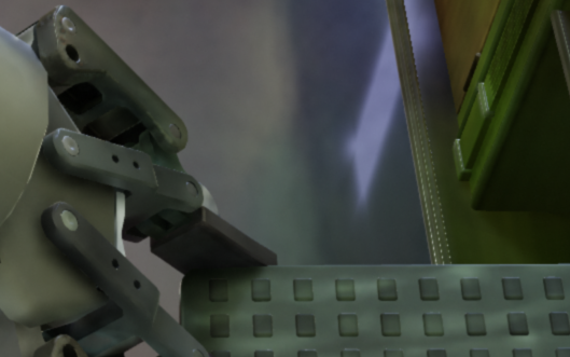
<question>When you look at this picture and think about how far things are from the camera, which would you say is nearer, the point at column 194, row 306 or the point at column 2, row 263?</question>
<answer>In this photo, of the point at column 194, row 306 and the point at column 2, row 263, the one closer to the camera is the point at column 2, row 263.</answer>
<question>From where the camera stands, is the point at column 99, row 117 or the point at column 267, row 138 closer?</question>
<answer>Measured from the camera, the closer of the point at column 99, row 117 and the point at column 267, row 138 is the point at column 99, row 117.</answer>
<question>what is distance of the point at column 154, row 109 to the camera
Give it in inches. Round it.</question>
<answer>In this image, the depth of the point at column 154, row 109 is roughly 20 inches.</answer>
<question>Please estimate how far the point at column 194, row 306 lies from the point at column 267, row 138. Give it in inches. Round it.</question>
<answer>distance from the point at column 194, row 306 to the point at column 267, row 138 is roughly 10 inches</answer>
